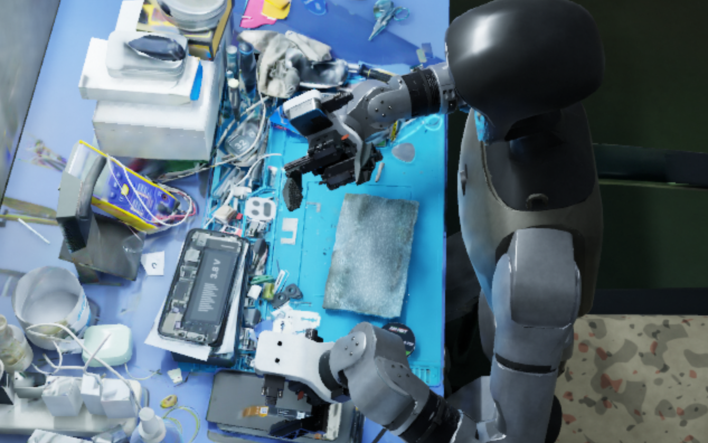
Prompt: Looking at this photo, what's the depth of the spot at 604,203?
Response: The spot at 604,203 appears at a camera distance of 2.35 metres.

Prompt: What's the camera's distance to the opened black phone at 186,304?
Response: The distance between the lens and the opened black phone at 186,304 is 1.30 metres.

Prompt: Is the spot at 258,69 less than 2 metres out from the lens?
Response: yes

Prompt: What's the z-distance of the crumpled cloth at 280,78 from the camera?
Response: The photo places the crumpled cloth at 280,78 at a depth of 1.49 metres.

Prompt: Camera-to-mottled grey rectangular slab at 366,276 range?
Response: Looking through the camera, the mottled grey rectangular slab at 366,276 is about 1.37 metres away.

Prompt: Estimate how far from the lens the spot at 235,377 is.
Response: The depth of the spot at 235,377 is 1.29 metres.

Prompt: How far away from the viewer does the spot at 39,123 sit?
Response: The z-distance from the camera to the spot at 39,123 is 1.50 metres.

